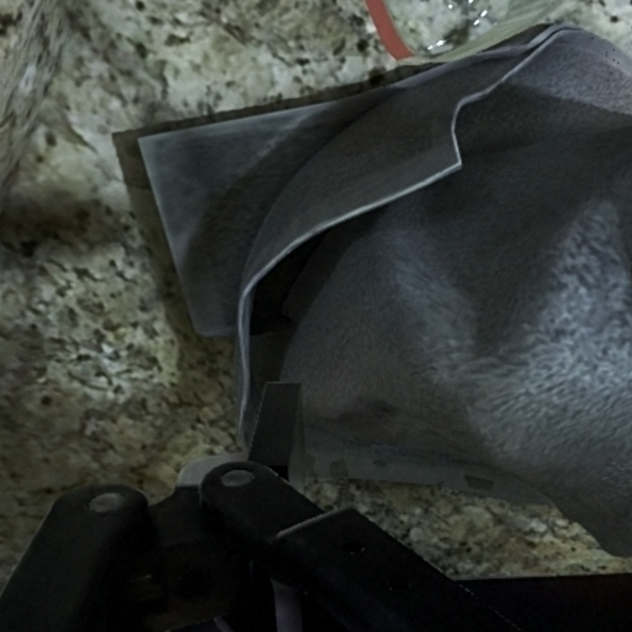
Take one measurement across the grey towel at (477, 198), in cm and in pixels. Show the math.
True size: about 23.4 cm
Edges: (404, 482), (520, 37)
Size in the image = sqrt((520 - 404)^2 + (482 - 37)^2) = 460 px
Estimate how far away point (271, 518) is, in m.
0.107
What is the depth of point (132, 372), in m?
0.428
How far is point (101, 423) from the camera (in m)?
0.440
